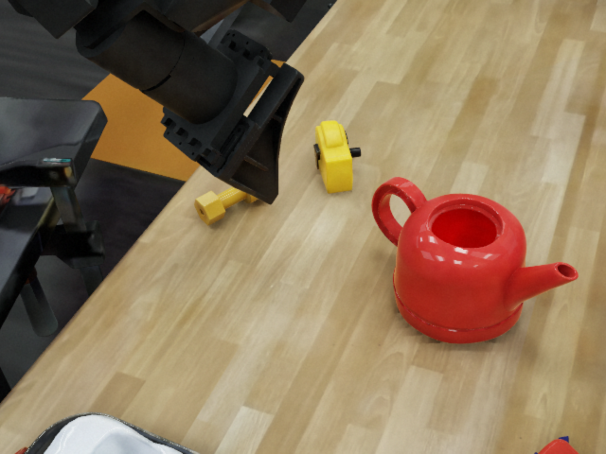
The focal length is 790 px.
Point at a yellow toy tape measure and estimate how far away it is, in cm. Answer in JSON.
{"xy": [327, 147], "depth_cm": 76.9}
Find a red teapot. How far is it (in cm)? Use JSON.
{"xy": [454, 278], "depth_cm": 59.4}
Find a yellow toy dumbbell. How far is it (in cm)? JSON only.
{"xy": [211, 203], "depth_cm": 74.1}
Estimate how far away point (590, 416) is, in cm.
58.1
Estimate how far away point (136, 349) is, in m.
0.646
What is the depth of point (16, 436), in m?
0.588
